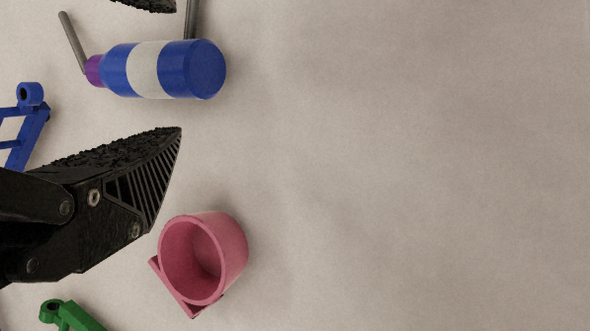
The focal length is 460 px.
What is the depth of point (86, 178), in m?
0.128
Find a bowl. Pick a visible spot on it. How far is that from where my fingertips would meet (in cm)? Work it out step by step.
Where the fingertips would meet: pixel (170, 70), depth ~ 20.0 cm
Bowl: pixel (212, 246), depth ~ 23.4 cm
Ahead = object depth - fingertip depth = 23.4 - 20.0 = 3.4 cm
Right of the fingertips ~ 1.0 cm
Down from the fingertips ~ 8.6 cm
Straight-line distance = sqrt(ahead**2 + right**2 + down**2) = sqrt(3.4**2 + 1.0**2 + 8.6**2) = 9.3 cm
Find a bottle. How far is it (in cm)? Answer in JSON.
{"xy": [193, 67], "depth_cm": 20.3}
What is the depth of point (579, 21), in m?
0.156
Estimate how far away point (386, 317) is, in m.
0.198
